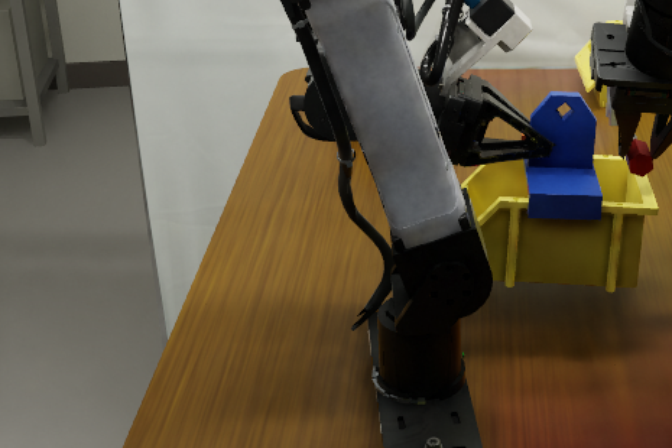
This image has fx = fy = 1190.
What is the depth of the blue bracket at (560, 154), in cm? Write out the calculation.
Physical span ≈ 10.9 cm
Endpoints: (556, 91), (565, 219)
Span in pixels = √((565 - 556)² + (219 - 91)²) = 128 px
Distance = focal length × physical span / span in pixels = 1190 × 10.9 / 128 = 101.3 cm
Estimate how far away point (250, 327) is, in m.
1.04
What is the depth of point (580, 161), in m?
1.02
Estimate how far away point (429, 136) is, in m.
0.81
